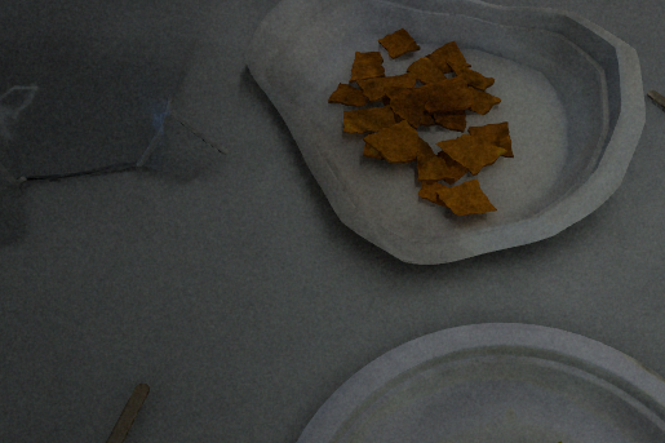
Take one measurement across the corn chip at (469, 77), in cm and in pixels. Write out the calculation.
Real size: about 2.5 cm
Opposite edges: (450, 69), (490, 86)
Apparent size = sqrt((490 - 450)^2 + (86 - 69)^2) = 43 px
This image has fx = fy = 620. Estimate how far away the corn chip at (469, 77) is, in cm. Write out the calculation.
Depth = focal length * real size / apparent size = 620 * 2.5 / 43 = 36.0 cm
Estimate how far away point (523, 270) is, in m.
0.26
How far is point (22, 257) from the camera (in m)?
0.27
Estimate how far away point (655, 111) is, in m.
0.32
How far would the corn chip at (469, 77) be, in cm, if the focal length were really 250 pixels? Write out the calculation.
Depth = focal length * real size / apparent size = 250 * 2.5 / 43 = 14.5 cm
